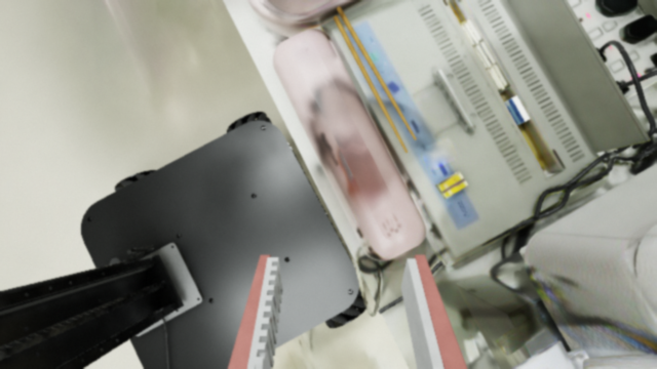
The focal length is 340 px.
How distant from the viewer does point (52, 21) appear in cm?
125.4

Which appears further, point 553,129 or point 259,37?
point 259,37

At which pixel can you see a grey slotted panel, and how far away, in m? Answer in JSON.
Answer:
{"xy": [480, 148], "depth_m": 0.462}

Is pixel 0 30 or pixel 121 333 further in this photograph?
pixel 0 30

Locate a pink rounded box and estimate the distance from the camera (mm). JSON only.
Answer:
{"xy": [318, 112], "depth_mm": 456}

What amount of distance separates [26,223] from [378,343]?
129.4 centimetres

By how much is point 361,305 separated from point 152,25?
1.234 metres

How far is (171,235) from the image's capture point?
0.884m

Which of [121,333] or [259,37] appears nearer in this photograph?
[259,37]

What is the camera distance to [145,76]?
4.048ft

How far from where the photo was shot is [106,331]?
61.9cm

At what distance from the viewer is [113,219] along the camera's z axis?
888 mm

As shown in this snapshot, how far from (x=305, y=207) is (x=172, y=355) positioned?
50.0cm

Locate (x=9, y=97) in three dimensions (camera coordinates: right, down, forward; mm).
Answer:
(-1154, -314, 1231)

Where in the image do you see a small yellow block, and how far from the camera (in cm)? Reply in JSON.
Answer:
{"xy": [451, 189], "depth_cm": 44.7}

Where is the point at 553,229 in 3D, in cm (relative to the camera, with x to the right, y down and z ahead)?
(20.4, 4.1, 30.9)

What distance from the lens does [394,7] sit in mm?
479

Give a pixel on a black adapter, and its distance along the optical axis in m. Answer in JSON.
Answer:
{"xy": [644, 32], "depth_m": 0.478}

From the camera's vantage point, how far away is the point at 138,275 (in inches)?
31.03

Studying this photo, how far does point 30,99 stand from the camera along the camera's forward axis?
4.035ft

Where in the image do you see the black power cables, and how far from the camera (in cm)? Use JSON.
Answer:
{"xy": [536, 211], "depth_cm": 44.2}

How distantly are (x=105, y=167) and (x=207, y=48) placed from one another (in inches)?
22.12
